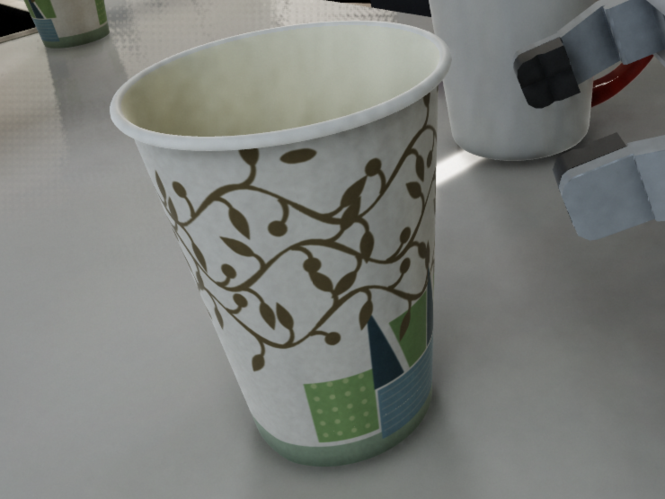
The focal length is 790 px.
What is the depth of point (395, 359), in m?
0.221
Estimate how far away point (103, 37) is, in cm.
71.3
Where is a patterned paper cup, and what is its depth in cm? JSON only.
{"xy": [347, 262], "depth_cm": 19.4}
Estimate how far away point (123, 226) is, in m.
0.386
